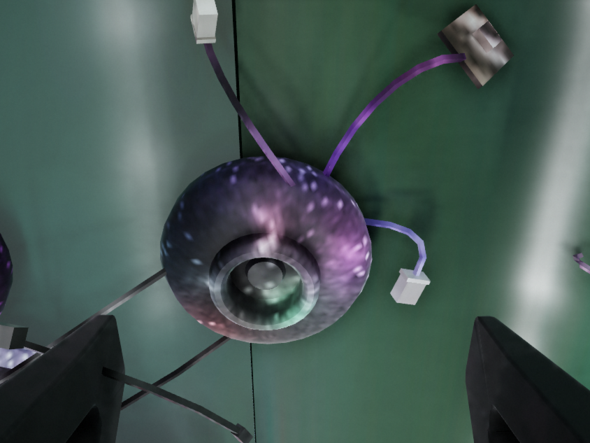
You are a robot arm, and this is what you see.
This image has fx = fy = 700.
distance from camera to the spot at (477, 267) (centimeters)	15.3
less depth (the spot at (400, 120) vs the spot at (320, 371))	spot at (400, 120)
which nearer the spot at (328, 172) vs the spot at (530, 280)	spot at (328, 172)
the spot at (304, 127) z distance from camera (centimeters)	13.5
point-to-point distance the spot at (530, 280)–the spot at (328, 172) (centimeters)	5.5
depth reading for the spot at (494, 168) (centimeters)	14.0
